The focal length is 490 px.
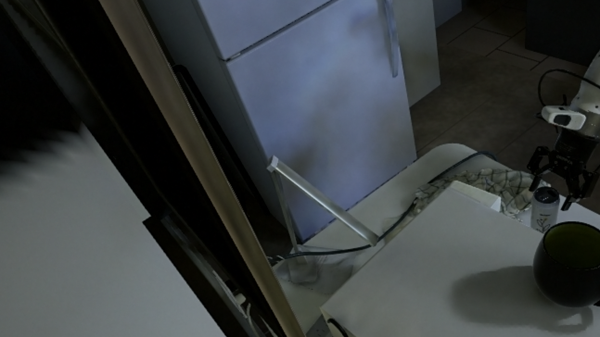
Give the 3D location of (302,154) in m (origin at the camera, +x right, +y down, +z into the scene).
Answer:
(0.012, -0.058, 2.022)

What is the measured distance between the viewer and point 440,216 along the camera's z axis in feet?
3.006

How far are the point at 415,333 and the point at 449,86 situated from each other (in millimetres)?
2449

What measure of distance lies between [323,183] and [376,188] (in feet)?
1.296

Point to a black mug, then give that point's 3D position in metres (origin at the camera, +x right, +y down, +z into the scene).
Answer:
(560,258), at (0.414, 0.143, 0.761)

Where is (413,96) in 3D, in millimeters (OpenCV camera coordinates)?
(667, -422, 2896)

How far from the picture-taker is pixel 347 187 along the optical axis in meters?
2.266

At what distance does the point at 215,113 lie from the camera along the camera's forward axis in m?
2.255

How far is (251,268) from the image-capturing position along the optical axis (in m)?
0.451

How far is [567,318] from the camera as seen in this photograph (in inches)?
27.97

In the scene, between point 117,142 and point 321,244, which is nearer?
point 321,244

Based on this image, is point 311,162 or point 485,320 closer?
point 485,320

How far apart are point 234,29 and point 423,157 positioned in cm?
73.3

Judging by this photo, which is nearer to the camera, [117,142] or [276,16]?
[276,16]

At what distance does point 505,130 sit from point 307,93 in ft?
4.094

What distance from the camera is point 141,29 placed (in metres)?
0.306

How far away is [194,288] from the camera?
2.350 m

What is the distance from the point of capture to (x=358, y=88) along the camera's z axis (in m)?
2.032

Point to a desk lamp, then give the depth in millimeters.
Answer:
[293, 177], 1068 millimeters
